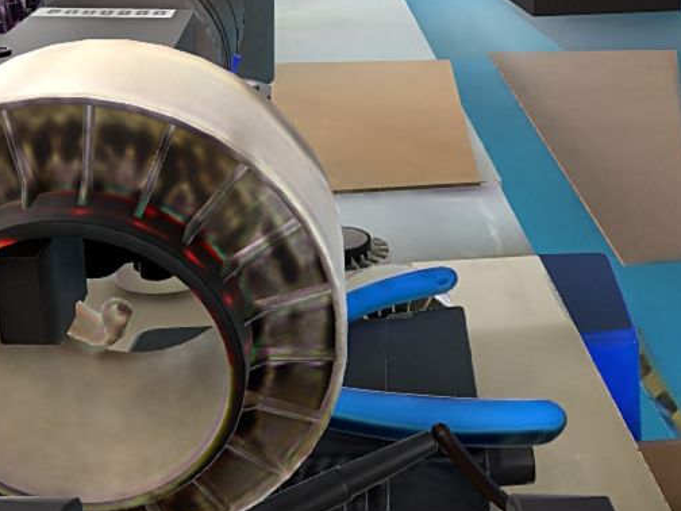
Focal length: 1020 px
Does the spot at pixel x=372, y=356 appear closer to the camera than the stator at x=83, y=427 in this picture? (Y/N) N
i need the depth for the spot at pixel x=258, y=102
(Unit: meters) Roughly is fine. 0.14 meters, roughly.
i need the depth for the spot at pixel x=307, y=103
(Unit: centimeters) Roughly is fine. 110 centimeters.
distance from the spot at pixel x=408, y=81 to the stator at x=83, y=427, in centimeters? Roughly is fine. Approximately 107 centimeters.
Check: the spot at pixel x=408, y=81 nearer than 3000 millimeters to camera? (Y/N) Y
